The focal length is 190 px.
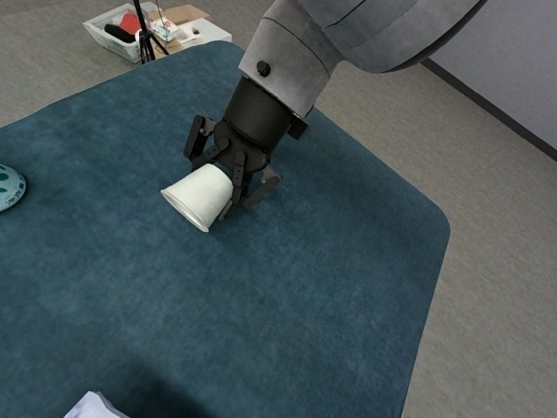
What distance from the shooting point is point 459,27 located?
111mm

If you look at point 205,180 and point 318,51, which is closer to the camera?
point 318,51

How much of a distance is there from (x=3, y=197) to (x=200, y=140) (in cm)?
24.6

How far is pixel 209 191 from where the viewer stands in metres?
0.226

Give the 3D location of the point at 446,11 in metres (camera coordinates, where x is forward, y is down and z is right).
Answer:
(0.102, -0.100, 0.084)

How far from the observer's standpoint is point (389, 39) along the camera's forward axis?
11.5cm

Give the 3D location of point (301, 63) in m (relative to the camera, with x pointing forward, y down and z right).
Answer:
(0.172, -0.129, 0.018)

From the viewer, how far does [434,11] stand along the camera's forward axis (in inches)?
3.99

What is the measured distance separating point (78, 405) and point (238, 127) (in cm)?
28.0

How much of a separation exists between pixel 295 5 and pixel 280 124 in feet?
0.302

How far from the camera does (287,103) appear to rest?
0.621 ft

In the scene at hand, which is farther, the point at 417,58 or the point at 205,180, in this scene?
the point at 205,180

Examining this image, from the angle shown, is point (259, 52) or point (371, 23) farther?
point (259, 52)

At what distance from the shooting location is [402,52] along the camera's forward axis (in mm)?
120

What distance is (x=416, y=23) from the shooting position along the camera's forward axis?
10.6 cm

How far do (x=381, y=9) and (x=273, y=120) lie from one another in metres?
0.116

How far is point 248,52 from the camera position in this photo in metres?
0.183

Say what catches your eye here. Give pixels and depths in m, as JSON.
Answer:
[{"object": "paper cup", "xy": [193, 189], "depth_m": 0.217}]
